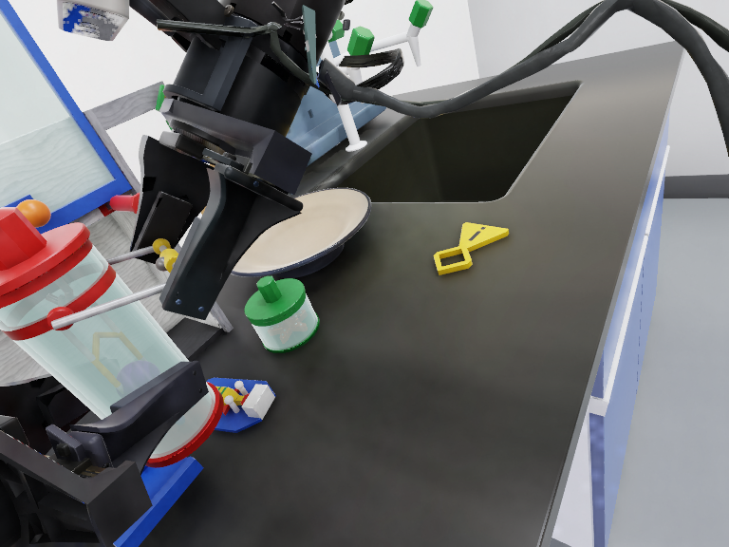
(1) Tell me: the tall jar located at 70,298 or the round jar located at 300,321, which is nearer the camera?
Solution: the tall jar
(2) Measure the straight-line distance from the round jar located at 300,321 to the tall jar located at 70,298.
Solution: 25.9 centimetres
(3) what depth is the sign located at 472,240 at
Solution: 49.5 centimetres
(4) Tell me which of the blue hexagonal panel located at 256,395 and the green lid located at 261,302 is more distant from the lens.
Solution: the green lid
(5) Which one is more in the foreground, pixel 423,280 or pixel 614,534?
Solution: pixel 423,280
